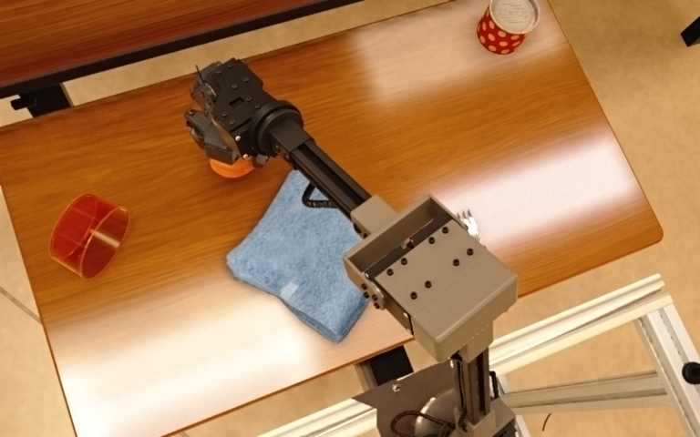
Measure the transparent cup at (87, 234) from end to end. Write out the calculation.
Physical size ≈ 7.9 cm
Opposite edges: (67, 268), (108, 201)
Size in pixels = √((108 − 67)² + (268 − 201)²) = 79 px
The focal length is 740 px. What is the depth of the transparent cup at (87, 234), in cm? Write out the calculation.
Depth = focal length × physical size / size in pixels = 740 × 7.9 / 79 = 74.0 cm
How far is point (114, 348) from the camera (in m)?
0.78
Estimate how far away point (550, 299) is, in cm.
154.5
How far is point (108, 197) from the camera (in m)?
0.82
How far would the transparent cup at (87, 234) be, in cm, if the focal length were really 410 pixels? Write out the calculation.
Depth = focal length × physical size / size in pixels = 410 × 7.9 / 79 = 41.0 cm
